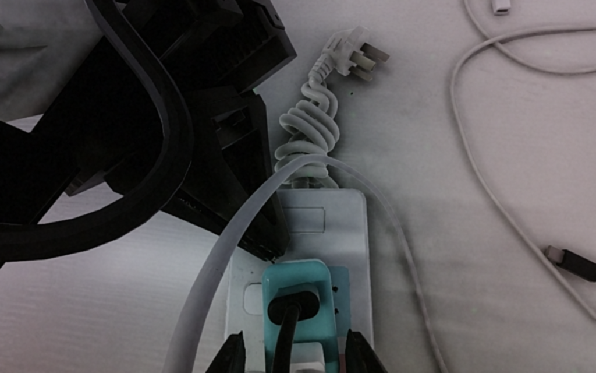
<question>Give me the range from the camera to the black usb connector seen at column 280, row 299.</question>
<answer>0.073 m</answer>
<question>From this vantage point, how far off is the white charging cable seen at column 184, row 355?</question>
<answer>0.027 m</answer>
<question>i need the depth for the spot at column 495, row 333</question>
<answer>0.148 m</answer>
<question>Need depth of the spot at column 156, row 357 from the camera.</question>
<answer>0.156 m</answer>
<question>Where along the depth axis is the spot at column 0, row 339, counting from the camera?</question>
<answer>0.165 m</answer>
<question>Calculate the distance from the white charging cable seen at column 184, row 355 to the black usb connector seen at column 280, row 299.</question>
<answer>0.049 m</answer>
<question>Let me know the depth of the spot at column 421, row 345.</question>
<answer>0.149 m</answer>
<question>Judge whether the spot at column 28, row 238 lies more than 0.01 m away from the camera. Answer yes or no.</question>
<answer>yes</answer>
